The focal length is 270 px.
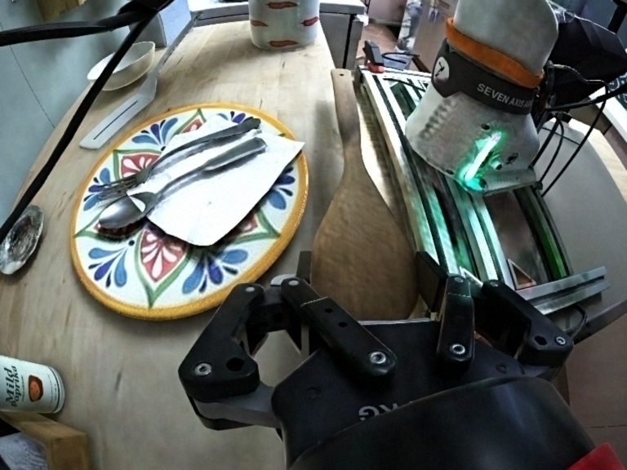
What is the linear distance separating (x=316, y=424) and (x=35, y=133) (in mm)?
585

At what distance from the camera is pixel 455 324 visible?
0.262 ft

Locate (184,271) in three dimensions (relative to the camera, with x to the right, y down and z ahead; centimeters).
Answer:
(-10.5, 3.0, 20.3)

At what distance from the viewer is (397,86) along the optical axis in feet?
1.497

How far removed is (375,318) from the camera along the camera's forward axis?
0.453 feet

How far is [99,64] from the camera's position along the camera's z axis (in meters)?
0.344

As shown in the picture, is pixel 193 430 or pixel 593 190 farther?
pixel 593 190

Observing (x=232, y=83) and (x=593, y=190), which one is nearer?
(x=232, y=83)

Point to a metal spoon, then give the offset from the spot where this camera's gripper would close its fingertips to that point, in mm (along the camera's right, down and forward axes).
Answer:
[126, 210], offset (-219, -41, 60)

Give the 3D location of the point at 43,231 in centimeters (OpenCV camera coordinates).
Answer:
(-34.0, -0.5, 22.2)

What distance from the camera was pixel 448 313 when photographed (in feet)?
0.282

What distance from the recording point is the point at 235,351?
75 mm

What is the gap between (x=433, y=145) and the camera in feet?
0.968

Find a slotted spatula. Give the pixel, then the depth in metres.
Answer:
(114, 120), 0.318 metres

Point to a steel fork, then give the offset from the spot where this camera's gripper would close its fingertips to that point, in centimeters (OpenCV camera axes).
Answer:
(240, 129), offset (-11.2, -13.4, 11.0)

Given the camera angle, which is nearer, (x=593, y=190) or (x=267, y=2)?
(x=267, y=2)

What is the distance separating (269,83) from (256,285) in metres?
0.353

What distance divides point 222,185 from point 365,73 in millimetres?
369

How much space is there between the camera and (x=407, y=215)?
0.329 metres

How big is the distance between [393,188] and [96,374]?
39.9 centimetres
